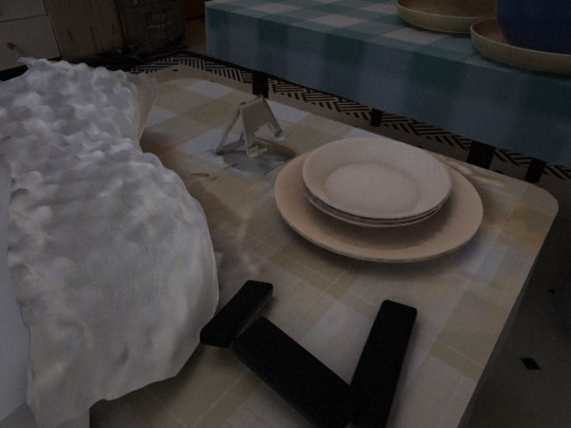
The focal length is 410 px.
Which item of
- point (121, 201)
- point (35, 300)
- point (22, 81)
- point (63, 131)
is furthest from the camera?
point (22, 81)

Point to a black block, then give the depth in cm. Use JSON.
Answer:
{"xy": [386, 358], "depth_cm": 25.9}

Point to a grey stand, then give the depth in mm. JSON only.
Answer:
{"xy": [253, 114], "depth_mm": 452}

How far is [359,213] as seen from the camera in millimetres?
353

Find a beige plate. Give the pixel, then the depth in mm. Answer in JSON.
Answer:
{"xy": [481, 29], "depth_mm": 583}

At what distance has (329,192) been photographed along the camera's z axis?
0.41 metres

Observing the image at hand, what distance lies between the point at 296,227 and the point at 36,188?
0.19 metres

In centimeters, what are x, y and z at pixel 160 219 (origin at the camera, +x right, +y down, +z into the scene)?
(-8.5, 0.4, 28.0)

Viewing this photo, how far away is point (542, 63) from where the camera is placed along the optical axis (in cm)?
46.5

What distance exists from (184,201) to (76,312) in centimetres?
12.0

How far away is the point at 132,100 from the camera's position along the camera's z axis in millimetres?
424

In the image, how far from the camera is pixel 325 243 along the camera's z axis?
0.34 m

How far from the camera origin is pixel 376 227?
38.3cm

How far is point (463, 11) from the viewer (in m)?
0.74

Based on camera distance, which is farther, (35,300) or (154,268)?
(154,268)

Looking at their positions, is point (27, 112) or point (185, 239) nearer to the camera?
point (185, 239)

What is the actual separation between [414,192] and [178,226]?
0.782ft

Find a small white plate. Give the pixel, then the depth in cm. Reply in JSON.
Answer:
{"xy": [386, 167], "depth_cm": 44.5}

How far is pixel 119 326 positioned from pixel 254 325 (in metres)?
0.08

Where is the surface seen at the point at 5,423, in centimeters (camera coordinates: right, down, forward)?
(-13.0, 9.7, 19.3)

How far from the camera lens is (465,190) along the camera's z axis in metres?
0.40
